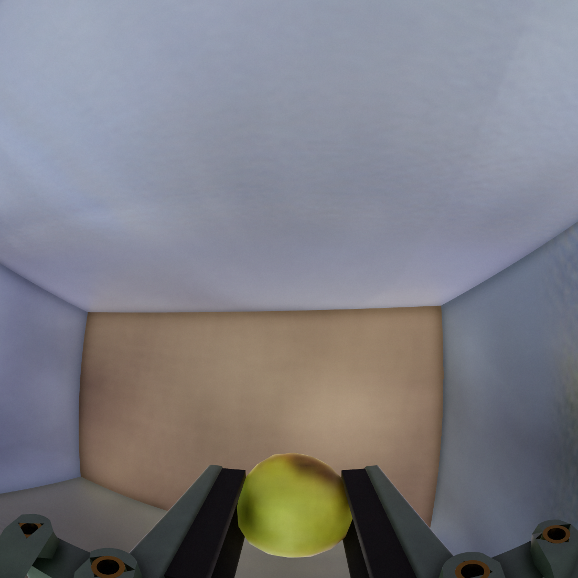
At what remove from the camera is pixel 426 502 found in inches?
6.79

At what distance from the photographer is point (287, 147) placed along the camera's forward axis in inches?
2.78

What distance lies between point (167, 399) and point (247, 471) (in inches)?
3.41

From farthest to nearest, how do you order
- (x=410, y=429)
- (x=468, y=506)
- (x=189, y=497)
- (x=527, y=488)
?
1. (x=410, y=429)
2. (x=468, y=506)
3. (x=527, y=488)
4. (x=189, y=497)

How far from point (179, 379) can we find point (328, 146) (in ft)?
0.70

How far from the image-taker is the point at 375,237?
11.3 cm

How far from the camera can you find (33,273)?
0.16 m

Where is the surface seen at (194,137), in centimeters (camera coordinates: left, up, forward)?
(2.5, 3.9, 6.8)

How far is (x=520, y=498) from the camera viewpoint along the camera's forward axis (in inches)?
3.34

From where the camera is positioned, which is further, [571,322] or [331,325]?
[331,325]

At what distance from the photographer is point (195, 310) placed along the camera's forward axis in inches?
9.29

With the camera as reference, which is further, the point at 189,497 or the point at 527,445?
the point at 527,445

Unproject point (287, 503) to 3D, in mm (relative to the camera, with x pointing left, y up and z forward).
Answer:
(1, -55, 63)

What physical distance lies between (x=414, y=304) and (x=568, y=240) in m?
0.14

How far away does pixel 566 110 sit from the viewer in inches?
1.46

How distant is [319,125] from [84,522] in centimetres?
26.8

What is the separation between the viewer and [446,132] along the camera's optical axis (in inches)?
2.24
